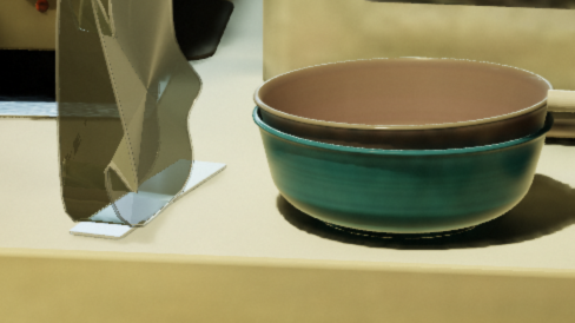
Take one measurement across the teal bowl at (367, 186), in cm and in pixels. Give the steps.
True size ≈ 10.0 cm
Edge pixels: (270, 171), (533, 175)
Apparent size = √((533 − 270)² + (175 − 171)²) = 263 px
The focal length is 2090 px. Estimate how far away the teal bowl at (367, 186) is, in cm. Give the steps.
Distance = focal length × true size / apparent size = 2090 × 10.0 / 263 = 79.5 cm
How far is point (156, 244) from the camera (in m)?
0.79
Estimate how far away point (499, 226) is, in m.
0.81
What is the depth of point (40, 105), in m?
0.99
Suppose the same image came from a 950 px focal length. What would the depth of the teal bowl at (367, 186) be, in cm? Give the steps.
Distance = focal length × true size / apparent size = 950 × 10.0 / 263 = 36.1 cm
